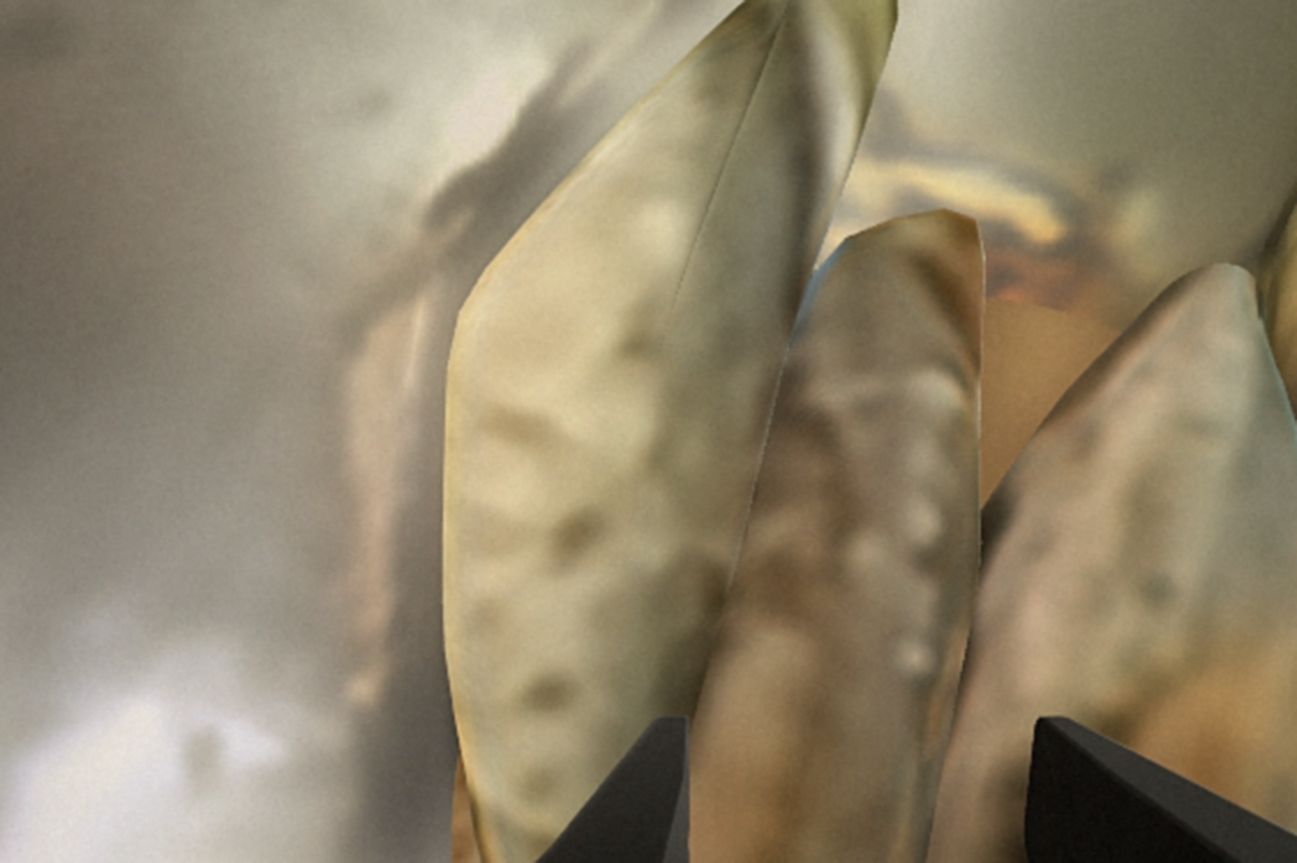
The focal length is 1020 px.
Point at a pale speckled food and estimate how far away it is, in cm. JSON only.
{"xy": [651, 471], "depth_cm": 11.5}
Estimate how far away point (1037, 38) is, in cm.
12.9
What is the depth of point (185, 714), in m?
0.124
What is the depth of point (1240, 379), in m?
0.116
